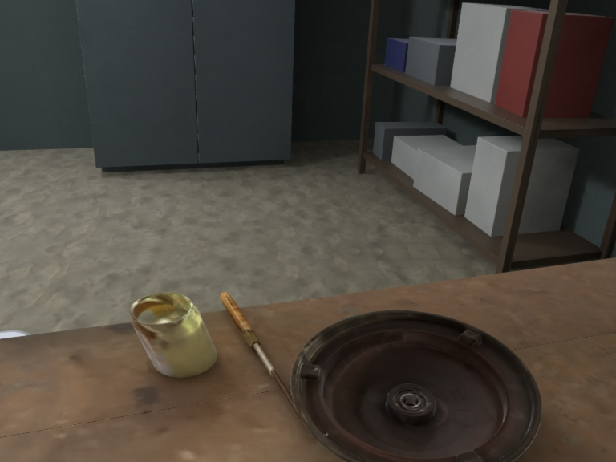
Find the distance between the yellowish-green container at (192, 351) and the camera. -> Approx. 56.8 centimeters.
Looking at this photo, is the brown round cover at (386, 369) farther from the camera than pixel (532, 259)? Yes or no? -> No.
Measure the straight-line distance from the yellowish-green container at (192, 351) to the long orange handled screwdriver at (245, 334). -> Approx. 7.3 centimeters.
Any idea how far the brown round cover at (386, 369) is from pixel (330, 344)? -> Approx. 6.3 centimeters.
